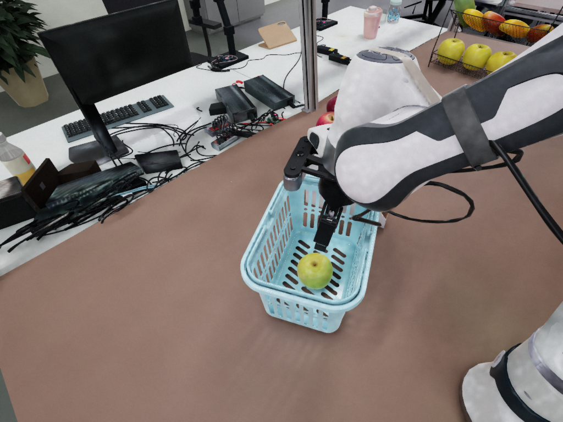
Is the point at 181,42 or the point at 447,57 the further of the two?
the point at 447,57

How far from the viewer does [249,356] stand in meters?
0.67

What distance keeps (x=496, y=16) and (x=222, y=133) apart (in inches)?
49.25

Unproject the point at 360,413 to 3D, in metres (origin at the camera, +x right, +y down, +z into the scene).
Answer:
(0.146, 0.374, 0.595)

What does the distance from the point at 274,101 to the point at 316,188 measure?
70.0 cm

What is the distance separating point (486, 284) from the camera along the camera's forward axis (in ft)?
2.50

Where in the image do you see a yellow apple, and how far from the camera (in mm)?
[448, 46], 1452 mm

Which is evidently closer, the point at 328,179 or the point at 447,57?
the point at 328,179

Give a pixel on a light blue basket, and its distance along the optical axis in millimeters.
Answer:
[362, 250], 637 millimeters

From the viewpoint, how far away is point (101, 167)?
114.3 centimetres

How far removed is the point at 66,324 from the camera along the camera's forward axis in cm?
73.7

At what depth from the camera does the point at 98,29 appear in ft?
3.04

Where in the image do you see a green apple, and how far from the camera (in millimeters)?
(316, 272), 712 millimeters

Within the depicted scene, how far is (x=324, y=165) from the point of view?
507 mm

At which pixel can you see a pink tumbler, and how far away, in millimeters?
[370,28], 1795 millimeters

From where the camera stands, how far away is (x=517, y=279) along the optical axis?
767mm

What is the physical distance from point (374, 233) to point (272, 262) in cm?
29.2

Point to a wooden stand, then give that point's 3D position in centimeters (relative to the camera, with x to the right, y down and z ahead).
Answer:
(281, 35), at (0.2, -100.0, 183.4)

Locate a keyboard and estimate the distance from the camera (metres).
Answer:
(155, 103), 1.417 metres

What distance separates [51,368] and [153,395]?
0.772 ft

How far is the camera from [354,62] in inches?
15.48

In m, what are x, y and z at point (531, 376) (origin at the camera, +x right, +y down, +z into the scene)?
(0.337, 0.223, 0.434)

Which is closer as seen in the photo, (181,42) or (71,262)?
(71,262)
